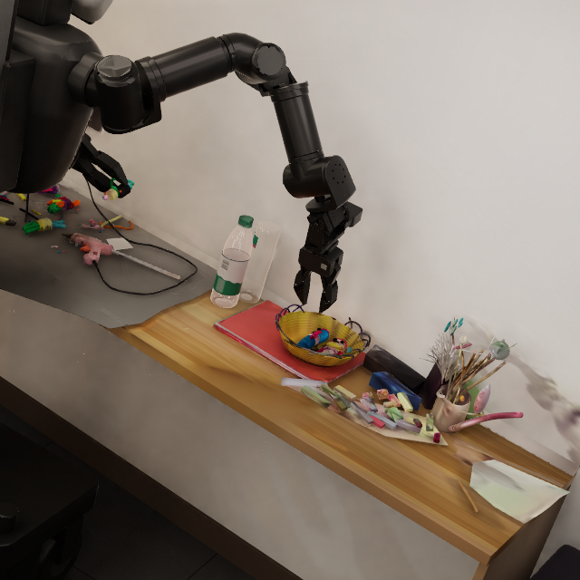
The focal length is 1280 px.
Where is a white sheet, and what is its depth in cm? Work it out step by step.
Position in the image: (513, 491)
Edge pixels: (471, 475), (548, 508)
Apparent span = √((548 − 471)² + (508 − 475)²) = 84 px
Real span ≈ 16.7 cm
Distance = focal length × real span / apparent span = 1280 × 16.7 / 84 = 254.5 cm
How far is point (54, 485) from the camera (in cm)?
299.8
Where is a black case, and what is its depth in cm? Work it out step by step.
Position in the image: (408, 374)
Edge pixels: (366, 353), (421, 389)
Apparent span = √((421 − 366)² + (389 − 353)²) = 66 px
Real span ≈ 14.8 cm
Distance = focal length × real span / apparent span = 1280 × 14.8 / 66 = 287.0 cm
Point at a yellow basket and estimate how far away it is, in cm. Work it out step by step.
Position in the image: (290, 334)
Edge pixels: (276, 326), (364, 350)
Apparent span = √((364 − 276)² + (350 − 326)²) = 91 px
Real span ≈ 21.0 cm
Distance = focal length × real span / apparent span = 1280 × 21.0 / 91 = 295.4 cm
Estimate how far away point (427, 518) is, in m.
2.47
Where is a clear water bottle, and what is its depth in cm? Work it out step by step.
Position in the image: (225, 289)
Edge pixels: (221, 307), (243, 228)
Apparent span = √((243 − 221)² + (307 − 228)²) = 82 px
Real span ≈ 20.0 cm
Distance = focal length × real span / apparent span = 1280 × 20.0 / 82 = 312.2 cm
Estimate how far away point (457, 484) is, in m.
2.60
